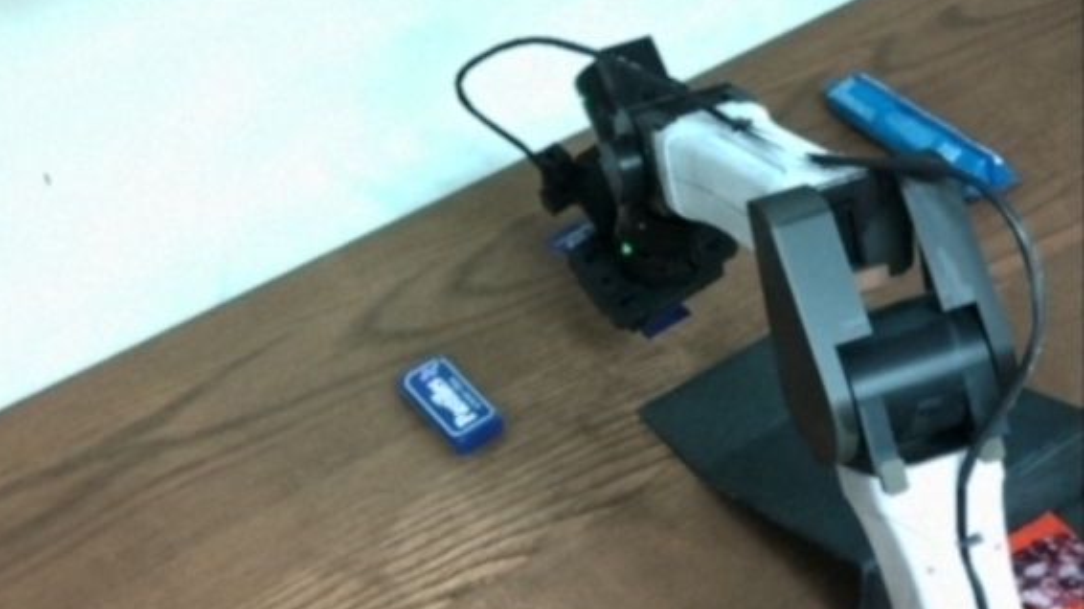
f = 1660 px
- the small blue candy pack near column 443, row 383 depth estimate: 1.2 meters
